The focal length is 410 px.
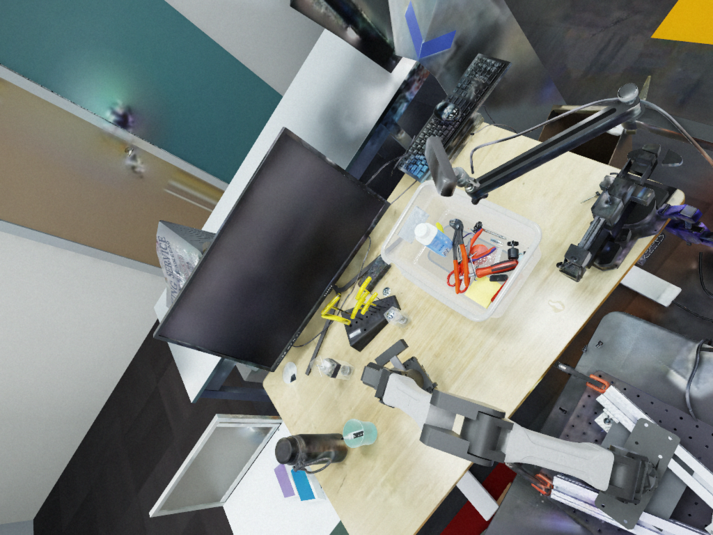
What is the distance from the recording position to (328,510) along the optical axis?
4.375 feet

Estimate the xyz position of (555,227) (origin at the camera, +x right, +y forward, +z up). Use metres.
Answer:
(0.518, 1.051, 0.104)

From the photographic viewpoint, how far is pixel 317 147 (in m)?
1.80

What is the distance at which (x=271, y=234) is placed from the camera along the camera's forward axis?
3.944ft

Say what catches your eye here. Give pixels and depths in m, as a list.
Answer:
- black monitor (262,299): 1.286 m
- black water bottle (313,451): 1.125 m

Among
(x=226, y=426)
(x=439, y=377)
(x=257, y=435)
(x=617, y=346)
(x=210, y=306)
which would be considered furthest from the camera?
(x=257, y=435)

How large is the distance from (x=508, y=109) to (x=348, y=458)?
4.897 ft

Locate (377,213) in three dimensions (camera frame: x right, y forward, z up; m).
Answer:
(0.067, 1.323, 0.176)

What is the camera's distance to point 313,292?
135.8 centimetres

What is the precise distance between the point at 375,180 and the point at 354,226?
1405 millimetres

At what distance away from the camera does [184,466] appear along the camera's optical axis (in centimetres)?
138.7

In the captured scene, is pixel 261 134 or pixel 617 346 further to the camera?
pixel 261 134

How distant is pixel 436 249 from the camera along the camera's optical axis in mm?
1167

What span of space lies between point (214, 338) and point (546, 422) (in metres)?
0.96

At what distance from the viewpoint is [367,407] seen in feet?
4.07

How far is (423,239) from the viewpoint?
1.14 metres

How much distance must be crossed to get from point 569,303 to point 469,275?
0.26 meters

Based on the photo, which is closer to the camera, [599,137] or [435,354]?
[435,354]
